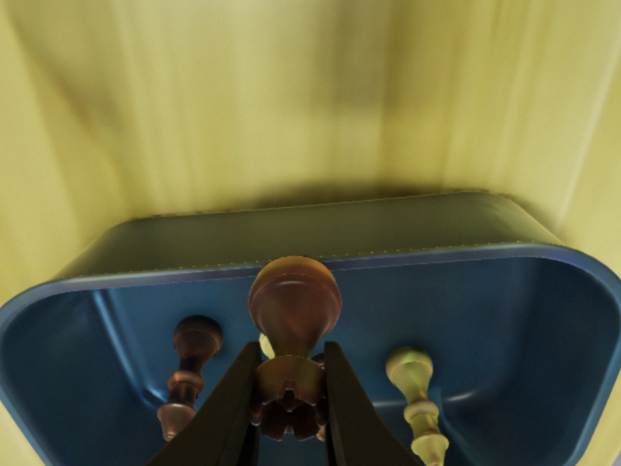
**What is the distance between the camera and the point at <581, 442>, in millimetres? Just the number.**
199

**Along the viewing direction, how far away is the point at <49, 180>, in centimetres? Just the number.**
19.2

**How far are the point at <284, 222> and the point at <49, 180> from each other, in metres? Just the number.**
0.106

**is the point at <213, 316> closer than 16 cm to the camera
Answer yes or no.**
no

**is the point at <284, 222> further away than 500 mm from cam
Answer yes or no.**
no

